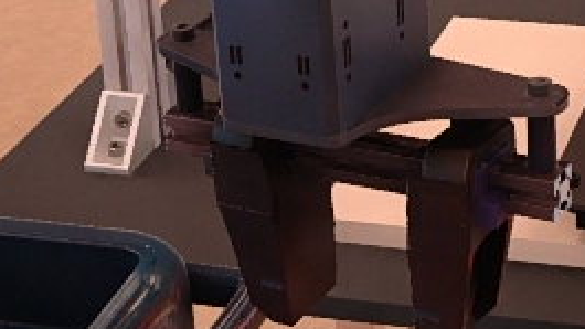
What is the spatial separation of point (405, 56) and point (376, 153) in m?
0.026

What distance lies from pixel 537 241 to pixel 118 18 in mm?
207

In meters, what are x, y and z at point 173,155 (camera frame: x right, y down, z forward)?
(-0.049, -0.004, 0.868)

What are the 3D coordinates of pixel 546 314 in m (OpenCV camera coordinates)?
(0.089, 0.053, 0.732)

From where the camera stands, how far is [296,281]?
0.496 meters

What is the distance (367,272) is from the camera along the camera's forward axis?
768 mm

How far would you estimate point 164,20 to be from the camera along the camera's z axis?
100.2 centimetres

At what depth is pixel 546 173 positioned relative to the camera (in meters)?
0.452

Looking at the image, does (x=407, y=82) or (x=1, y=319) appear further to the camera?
(x=1, y=319)

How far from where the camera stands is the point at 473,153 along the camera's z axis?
0.453 m

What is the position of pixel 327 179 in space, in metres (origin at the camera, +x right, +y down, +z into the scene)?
(0.008, 0.004, 0.480)

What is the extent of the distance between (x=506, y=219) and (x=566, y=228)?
294 millimetres

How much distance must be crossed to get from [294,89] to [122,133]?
0.443 m

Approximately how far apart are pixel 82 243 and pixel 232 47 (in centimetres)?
26.4

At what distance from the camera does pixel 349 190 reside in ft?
2.645

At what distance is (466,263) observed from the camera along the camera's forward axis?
461mm

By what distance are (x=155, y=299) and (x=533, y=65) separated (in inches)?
11.72

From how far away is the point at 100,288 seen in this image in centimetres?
69.5

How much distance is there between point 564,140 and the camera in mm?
835
